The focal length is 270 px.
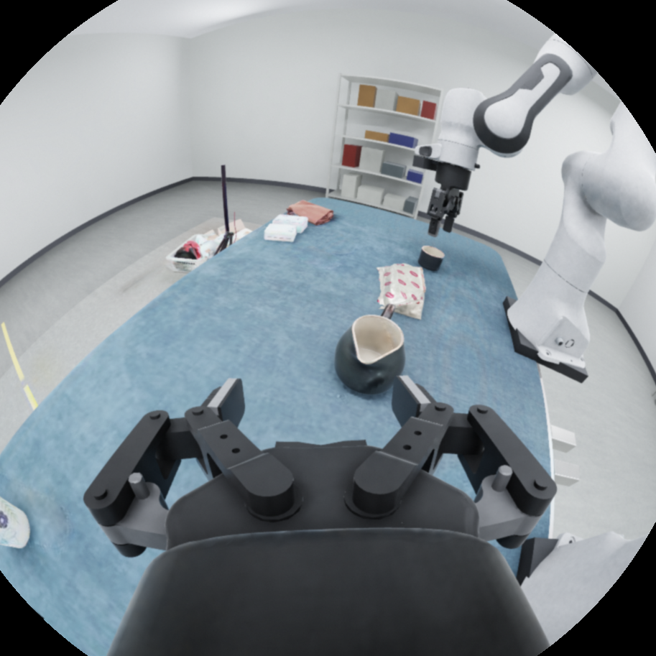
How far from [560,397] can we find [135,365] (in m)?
2.133

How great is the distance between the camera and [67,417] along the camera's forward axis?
8.56 inches

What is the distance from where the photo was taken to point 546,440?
0.281 metres

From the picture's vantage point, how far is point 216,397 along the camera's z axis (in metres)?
0.114

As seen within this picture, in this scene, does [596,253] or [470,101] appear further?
[470,101]

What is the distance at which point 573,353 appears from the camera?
15.21 inches

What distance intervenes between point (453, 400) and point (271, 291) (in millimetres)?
337

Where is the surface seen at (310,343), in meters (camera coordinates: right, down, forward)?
(-0.024, 0.022, 0.373)

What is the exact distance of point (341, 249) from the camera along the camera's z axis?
0.605m

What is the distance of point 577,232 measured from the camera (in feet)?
0.951

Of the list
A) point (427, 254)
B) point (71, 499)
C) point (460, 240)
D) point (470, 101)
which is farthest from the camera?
point (460, 240)

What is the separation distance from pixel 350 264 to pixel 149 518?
1.800 feet

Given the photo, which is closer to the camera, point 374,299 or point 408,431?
point 408,431

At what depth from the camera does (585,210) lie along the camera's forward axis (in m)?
0.285

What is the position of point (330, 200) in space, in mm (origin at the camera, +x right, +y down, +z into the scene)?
(15, -477, 925)

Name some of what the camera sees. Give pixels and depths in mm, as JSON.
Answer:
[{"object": "black pitcher", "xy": [365, 347], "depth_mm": 371}, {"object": "rust orange cloth", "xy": [318, 211], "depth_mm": 736}]

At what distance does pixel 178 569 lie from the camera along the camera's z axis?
20mm

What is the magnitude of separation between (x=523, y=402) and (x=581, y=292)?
228 millimetres
